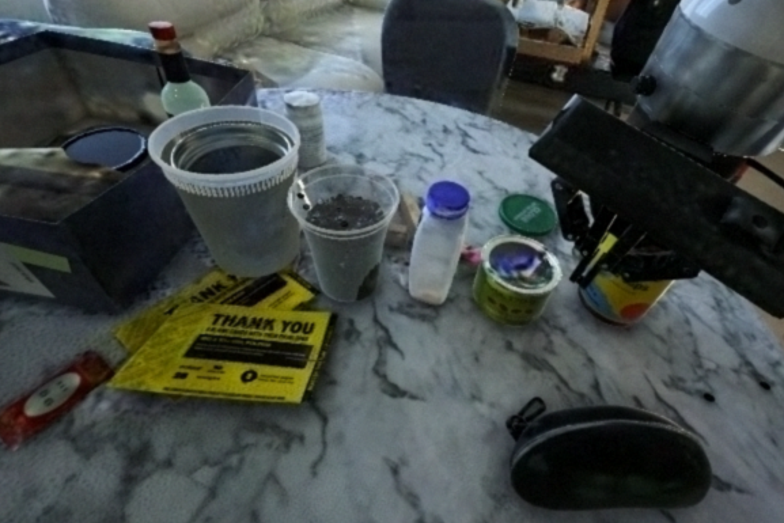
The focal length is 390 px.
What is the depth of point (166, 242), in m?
0.402
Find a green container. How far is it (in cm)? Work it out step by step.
Location: (536, 268)
Edges: (490, 319), (534, 240)
Size in pixels = sqrt((534 - 490)^2 + (319 - 240)^2) = 90 px
True size: about 10.3 cm
Depth = focal length * true size / size in pixels = 390 * 10.3 / 90 = 44.6 cm
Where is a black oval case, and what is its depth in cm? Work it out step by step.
Location: (601, 444)
Edges: (512, 450), (711, 470)
Size in pixels = sqrt((711 - 512)^2 + (470 - 450)^2) = 200 px
True size: about 14.9 cm
Depth = focal length * true size / size in pixels = 390 * 14.9 / 200 = 29.1 cm
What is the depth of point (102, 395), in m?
0.316
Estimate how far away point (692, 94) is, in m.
0.196
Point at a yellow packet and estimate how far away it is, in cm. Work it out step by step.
Location: (178, 348)
Edges: (142, 345), (324, 359)
Size in pixels = sqrt((324 - 142)^2 + (359 - 345)^2) = 183 px
True size: about 15.3 cm
Depth = focal length * true size / size in pixels = 390 * 15.3 / 183 = 32.6 cm
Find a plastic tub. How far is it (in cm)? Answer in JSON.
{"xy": [253, 199], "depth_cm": 32.8}
